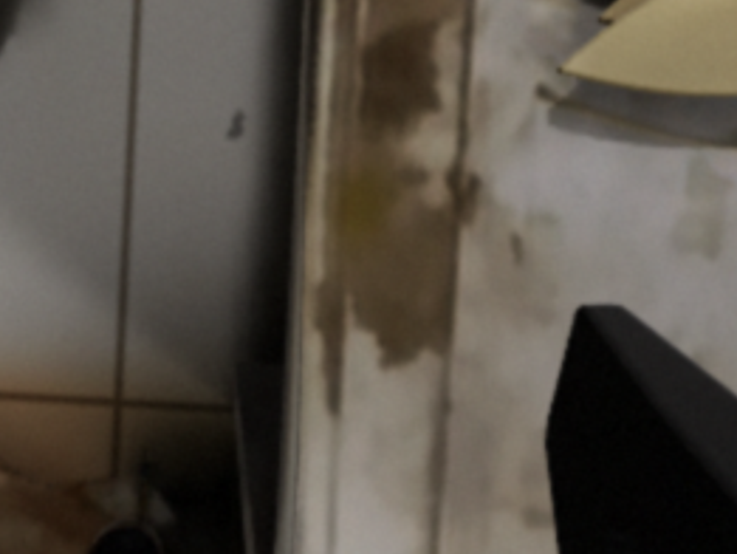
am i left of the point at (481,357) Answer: yes
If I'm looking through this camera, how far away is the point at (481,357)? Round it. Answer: The camera is separated from the point at (481,357) by 27cm.
